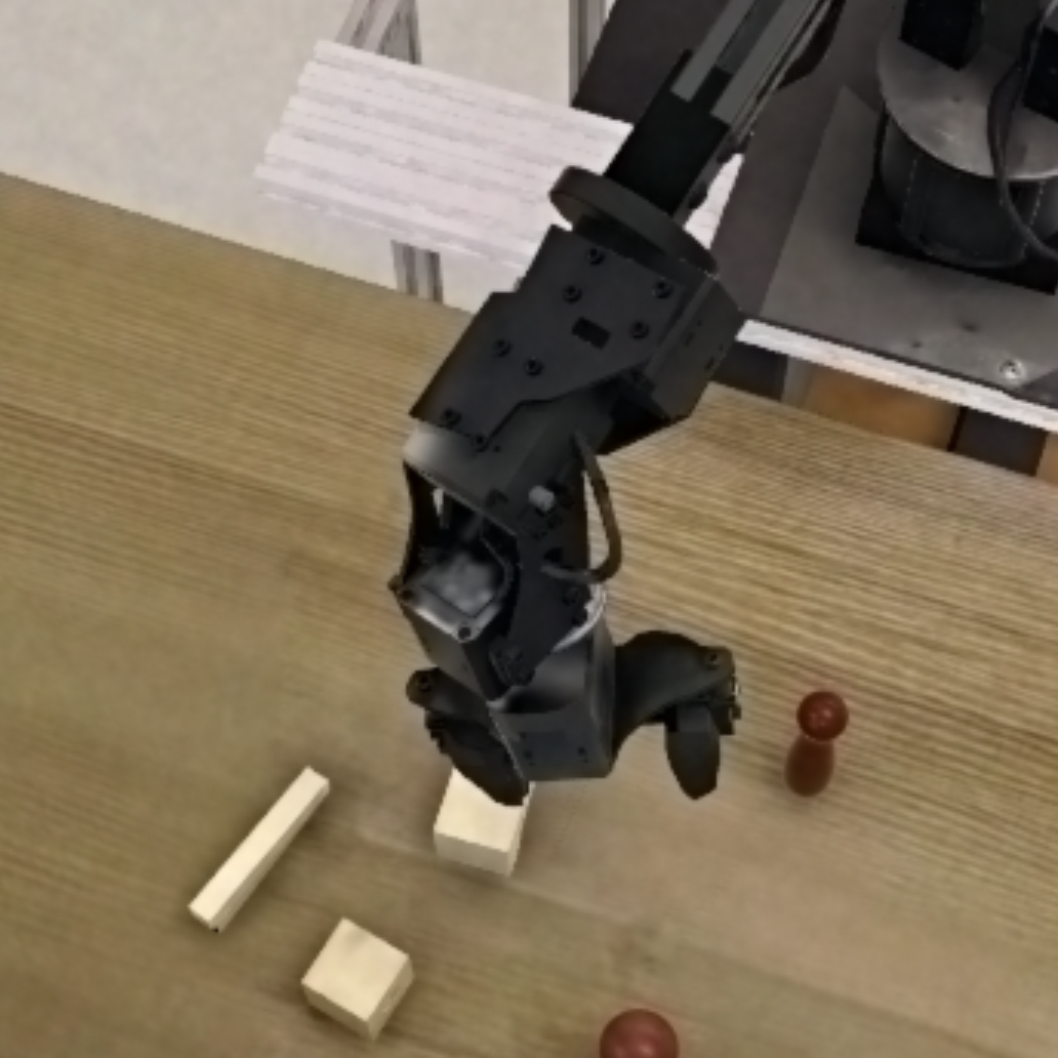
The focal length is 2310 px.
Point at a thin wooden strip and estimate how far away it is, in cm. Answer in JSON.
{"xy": [222, 890], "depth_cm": 85.0}
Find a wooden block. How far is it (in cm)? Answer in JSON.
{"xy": [364, 988], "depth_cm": 82.4}
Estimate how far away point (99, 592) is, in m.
0.921
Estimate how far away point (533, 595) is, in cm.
62.4
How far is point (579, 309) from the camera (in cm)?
59.8
